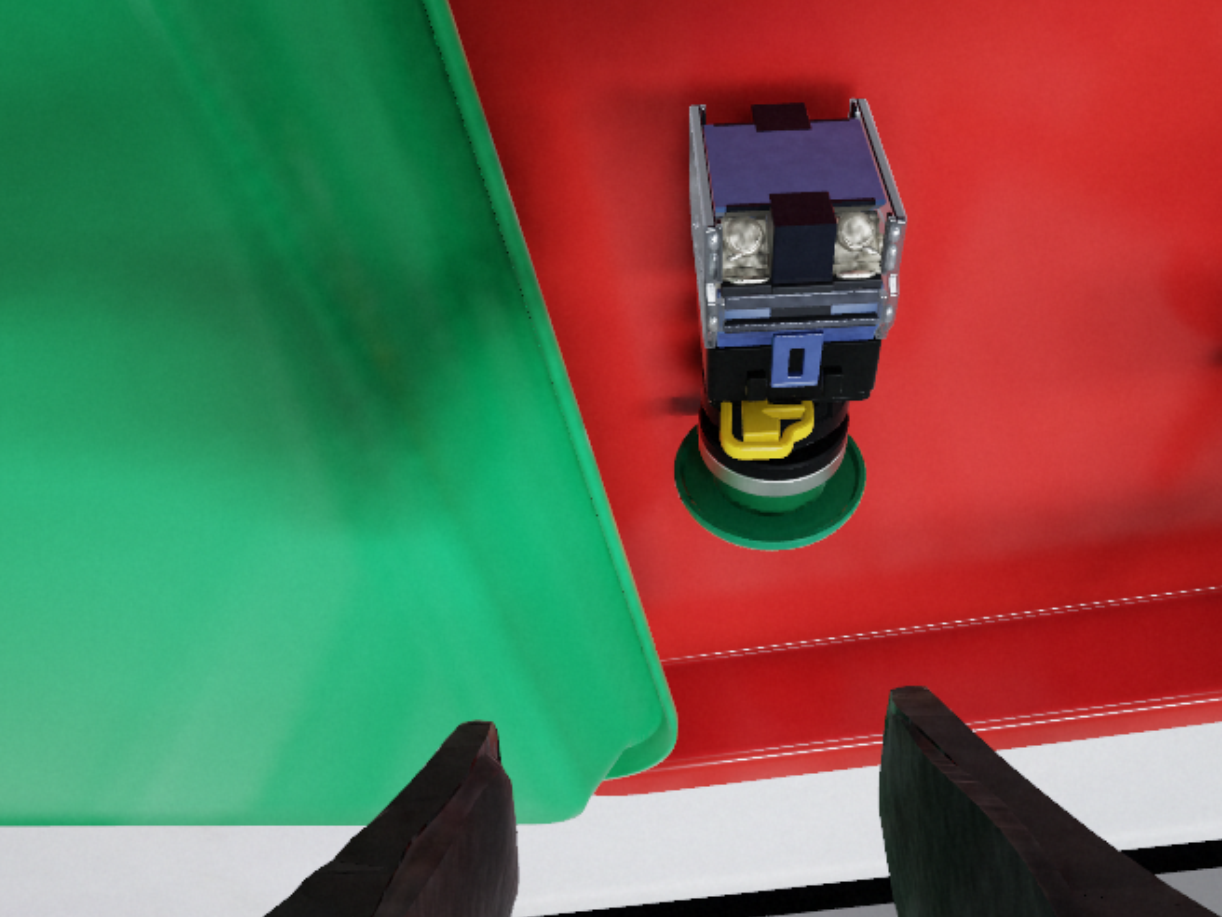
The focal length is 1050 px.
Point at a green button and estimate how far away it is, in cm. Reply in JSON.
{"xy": [764, 220], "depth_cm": 14.9}
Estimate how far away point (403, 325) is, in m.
0.134
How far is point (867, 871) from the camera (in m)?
0.442
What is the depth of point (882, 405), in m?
0.224
